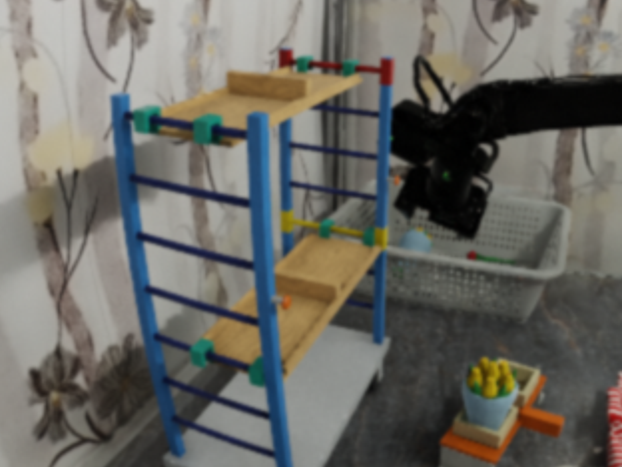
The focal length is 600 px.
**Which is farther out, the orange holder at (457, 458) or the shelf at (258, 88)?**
The orange holder.

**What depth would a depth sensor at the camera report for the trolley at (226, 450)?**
About 54.6cm.

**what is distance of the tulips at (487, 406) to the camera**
About 53.5cm.

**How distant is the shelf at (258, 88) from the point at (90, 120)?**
About 21.2cm.

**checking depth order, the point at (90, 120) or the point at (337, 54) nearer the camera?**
The point at (90, 120).

